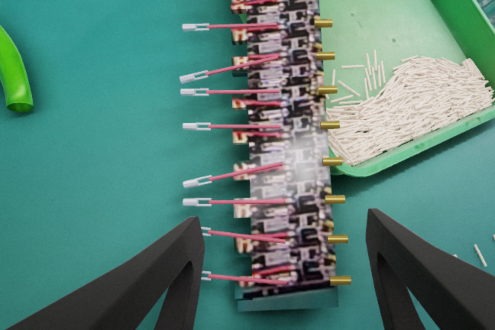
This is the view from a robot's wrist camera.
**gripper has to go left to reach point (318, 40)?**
no

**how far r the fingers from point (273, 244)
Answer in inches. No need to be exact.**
1 inch

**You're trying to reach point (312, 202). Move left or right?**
right

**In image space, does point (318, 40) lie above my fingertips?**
yes

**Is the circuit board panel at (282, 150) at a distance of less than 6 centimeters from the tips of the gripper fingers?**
yes

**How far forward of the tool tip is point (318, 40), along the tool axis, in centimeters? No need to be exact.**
7 centimeters

